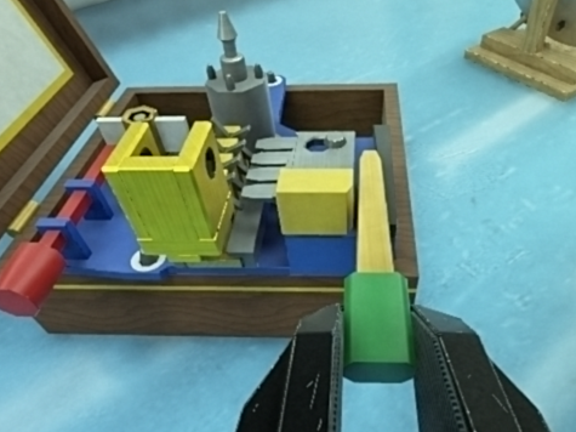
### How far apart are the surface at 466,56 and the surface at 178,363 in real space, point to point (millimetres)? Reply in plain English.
The distance separating the surface at 466,56 and the surface at 178,363 is roughly 341 mm.

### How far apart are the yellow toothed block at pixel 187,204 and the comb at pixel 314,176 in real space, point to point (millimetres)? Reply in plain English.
The distance separating the yellow toothed block at pixel 187,204 and the comb at pixel 314,176 is roughly 39 mm.

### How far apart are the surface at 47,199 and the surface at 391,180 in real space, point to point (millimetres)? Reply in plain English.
The distance separating the surface at 47,199 and the surface at 391,180 is roughly 152 mm.

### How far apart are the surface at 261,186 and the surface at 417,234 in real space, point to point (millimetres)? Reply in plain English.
The distance separating the surface at 261,186 and the surface at 417,234 is roughly 108 mm.

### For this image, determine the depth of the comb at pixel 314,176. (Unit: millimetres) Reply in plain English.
The scene depth at the comb at pixel 314,176 is 132 mm.

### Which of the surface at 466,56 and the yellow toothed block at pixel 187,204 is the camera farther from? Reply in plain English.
Seen from the camera, of the surface at 466,56 and the yellow toothed block at pixel 187,204 the further one is the surface at 466,56.

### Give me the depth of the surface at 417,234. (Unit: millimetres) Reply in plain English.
The surface at 417,234 is at a depth of 226 mm.

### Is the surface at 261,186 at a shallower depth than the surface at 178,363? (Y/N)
Y

